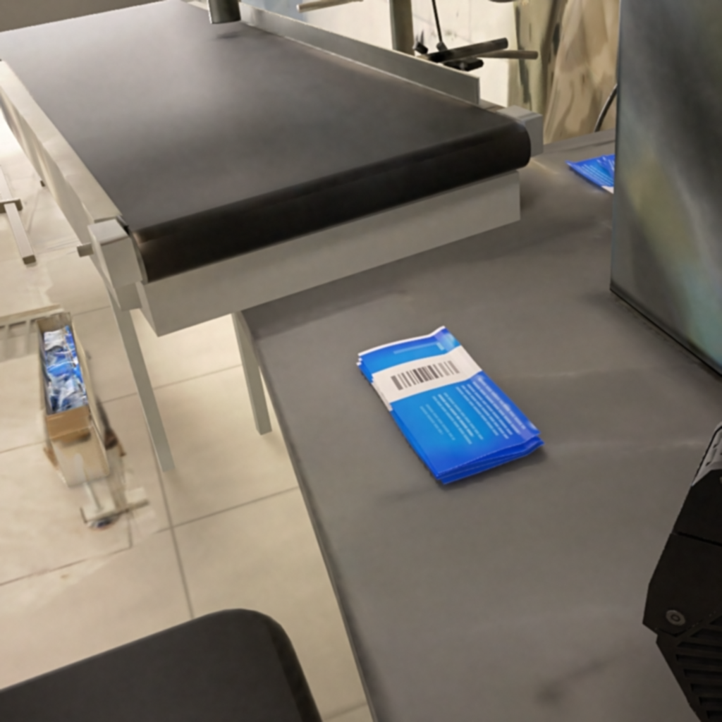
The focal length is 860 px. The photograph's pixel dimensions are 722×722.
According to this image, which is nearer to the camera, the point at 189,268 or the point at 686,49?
the point at 686,49

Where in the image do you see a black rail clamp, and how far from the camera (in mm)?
(466,63), 766 mm

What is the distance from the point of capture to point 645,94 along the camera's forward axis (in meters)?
0.464

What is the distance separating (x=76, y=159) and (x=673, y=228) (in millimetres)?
462

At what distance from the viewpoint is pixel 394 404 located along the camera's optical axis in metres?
0.473

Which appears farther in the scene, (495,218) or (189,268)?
(495,218)

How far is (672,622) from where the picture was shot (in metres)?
0.215

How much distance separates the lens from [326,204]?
22.95 inches

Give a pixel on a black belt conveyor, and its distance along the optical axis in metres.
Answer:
(199, 197), 0.585 metres

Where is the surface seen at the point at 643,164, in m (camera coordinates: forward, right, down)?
(0.483, 0.158, -0.110)

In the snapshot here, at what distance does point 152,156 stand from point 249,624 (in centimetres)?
47.4

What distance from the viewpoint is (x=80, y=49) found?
1102 mm

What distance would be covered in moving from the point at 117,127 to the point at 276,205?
0.881 feet

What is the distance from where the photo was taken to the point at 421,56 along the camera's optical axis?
76.4 cm

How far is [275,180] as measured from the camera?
1.955ft

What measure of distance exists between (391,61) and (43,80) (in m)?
0.419

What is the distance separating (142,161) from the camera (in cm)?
66.6

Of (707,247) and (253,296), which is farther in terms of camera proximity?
(253,296)

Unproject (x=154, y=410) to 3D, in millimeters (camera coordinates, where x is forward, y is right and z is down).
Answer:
(1571, -375, 90)

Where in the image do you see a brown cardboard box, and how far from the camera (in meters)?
[72,436], 1.584 meters
